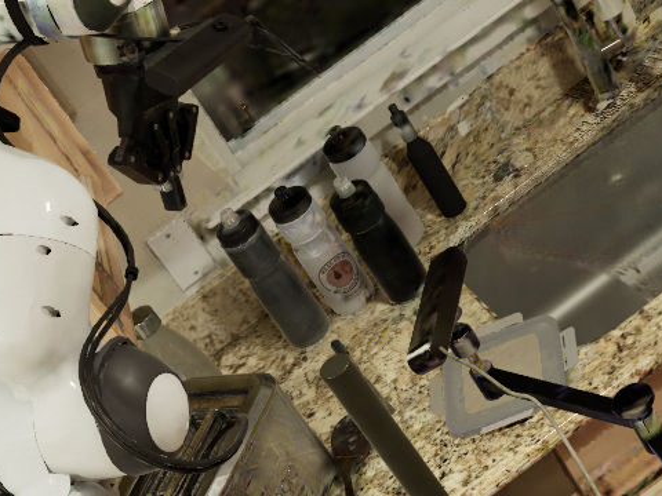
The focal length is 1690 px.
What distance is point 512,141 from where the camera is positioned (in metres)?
2.713

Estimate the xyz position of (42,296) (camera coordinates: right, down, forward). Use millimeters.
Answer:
(-239, 41, 1398)

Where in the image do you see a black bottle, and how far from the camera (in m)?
(382, 259), 2.482 m

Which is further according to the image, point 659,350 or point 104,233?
point 659,350

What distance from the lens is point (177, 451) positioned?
1.446 metres

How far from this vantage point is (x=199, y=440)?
221.7 centimetres

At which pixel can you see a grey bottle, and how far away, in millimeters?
(258, 259), 2473 millimeters

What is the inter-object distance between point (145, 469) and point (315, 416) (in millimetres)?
1025

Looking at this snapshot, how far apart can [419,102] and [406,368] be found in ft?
1.554

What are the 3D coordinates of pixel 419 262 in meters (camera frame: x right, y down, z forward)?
(0.133, 0.022, 2.528)

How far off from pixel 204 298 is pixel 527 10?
0.678 metres

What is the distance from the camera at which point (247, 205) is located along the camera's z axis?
2.607 m

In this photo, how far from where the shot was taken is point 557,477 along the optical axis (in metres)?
2.253

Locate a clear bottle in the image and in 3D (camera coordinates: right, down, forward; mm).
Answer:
[317, 240], at (-19, -11, 2501)

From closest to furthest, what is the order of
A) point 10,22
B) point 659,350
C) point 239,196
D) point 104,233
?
point 10,22 < point 104,233 < point 659,350 < point 239,196

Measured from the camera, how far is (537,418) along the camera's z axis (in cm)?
221.3

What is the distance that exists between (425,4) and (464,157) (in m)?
0.252

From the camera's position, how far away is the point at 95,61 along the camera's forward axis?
163.1cm

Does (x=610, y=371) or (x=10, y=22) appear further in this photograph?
(x=610, y=371)

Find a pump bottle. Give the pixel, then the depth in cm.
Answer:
(422, 160), 257.2 cm

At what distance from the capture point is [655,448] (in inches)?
65.37
